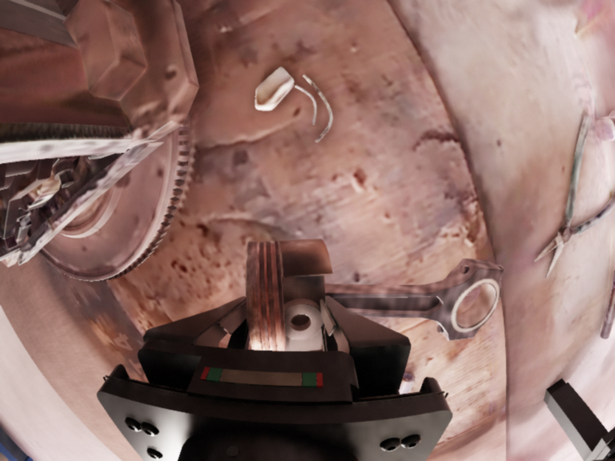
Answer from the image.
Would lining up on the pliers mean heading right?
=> yes
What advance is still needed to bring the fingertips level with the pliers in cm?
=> 7.4 centimeters
